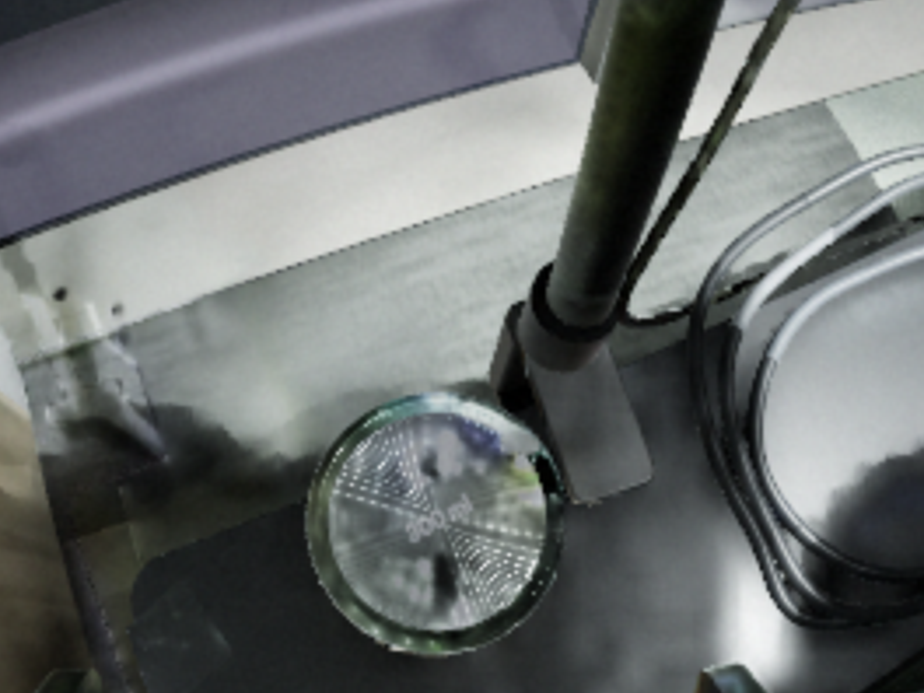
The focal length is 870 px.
(1) Would the metal cylindrical container make it through a 2.7cm-wide passage? True or false?
Solution: false
(2) Distance of the cable coil from the lens? Measure in cm. No need to be exact. Reply in plain English.
Solution: Approximately 25cm.
(3) How far away from the viewer does the metal cylindrical container sit? Measure in cm. No need to be exact. Reply in plain English.
Solution: I'd say 19cm.
(4) I'm wondering how far the metal cylindrical container located at <435, 516> is from the cable coil located at <761, 512>. Measure in cm. No need to be exact. Reply in plain English.
Solution: Just about 12cm.
